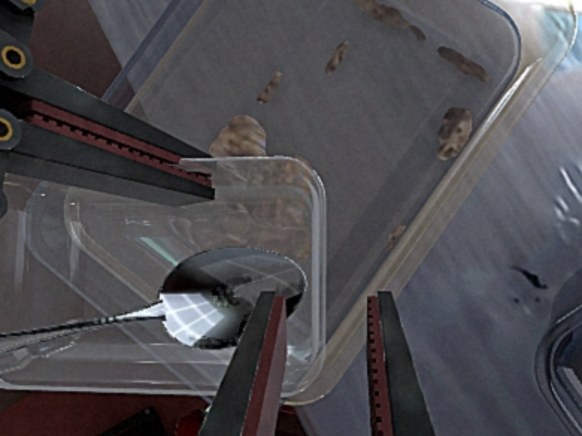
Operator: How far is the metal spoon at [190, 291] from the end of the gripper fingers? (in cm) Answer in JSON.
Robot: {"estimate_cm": 8.0}
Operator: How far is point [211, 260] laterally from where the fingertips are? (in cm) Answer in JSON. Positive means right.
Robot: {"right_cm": -4.9}
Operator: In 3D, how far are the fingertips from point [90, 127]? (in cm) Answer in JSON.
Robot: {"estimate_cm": 9.4}
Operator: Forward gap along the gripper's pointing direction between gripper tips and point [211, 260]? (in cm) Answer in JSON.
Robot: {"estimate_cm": 6.0}
